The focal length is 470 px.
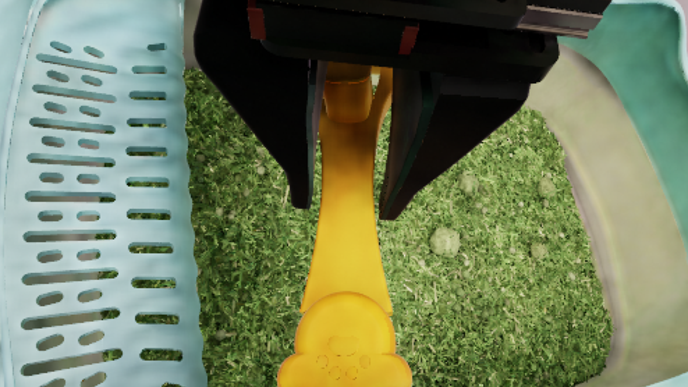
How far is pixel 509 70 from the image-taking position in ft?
0.31

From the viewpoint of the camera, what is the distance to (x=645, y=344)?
371 millimetres

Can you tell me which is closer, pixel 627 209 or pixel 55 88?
pixel 55 88

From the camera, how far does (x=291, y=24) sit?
89 mm

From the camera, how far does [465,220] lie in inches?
15.17

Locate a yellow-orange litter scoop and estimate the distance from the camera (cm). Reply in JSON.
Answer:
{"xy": [354, 366], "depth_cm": 13.7}

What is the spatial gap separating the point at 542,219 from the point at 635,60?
0.16 m

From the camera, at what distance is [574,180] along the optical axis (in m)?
0.46

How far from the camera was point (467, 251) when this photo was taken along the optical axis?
0.38 meters

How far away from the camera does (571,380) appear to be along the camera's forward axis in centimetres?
35.8

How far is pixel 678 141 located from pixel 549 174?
0.11 m

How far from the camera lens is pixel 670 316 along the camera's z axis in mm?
361

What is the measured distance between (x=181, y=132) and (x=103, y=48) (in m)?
0.06

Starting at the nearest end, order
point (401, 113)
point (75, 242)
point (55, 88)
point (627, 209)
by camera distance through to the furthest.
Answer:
1. point (401, 113)
2. point (75, 242)
3. point (55, 88)
4. point (627, 209)

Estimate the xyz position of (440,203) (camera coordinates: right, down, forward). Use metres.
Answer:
(0.083, 0.009, 0.388)

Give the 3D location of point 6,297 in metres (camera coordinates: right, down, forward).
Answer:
(-0.128, 0.040, 0.193)

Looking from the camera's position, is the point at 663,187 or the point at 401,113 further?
the point at 663,187

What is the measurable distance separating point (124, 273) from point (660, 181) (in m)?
0.41
